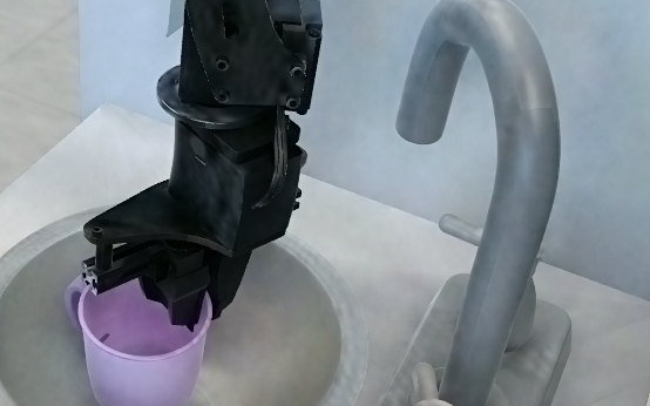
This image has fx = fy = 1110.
Give an estimate of the distance between the spout at column 491, row 304 and the spot at pixel column 279, row 259. Measure in mm.
151 millimetres.
Between the spot at pixel column 458, row 198 and the spot at pixel column 414, row 114, how far is it, in mm?
107 millimetres.
Find the distance between the spot at pixel column 415, row 171 and the camera. Measure in mm.
510 millimetres.
depth from camera for the spout at column 491, row 304
Measure in mm.
364 millimetres.
Camera-to-spot at pixel column 391, row 101 range, in mm?
495 millimetres.
Does the spot at pixel column 414, row 114 or the spot at pixel column 549, row 264 sit farther from the camera?
The spot at pixel column 549, row 264.
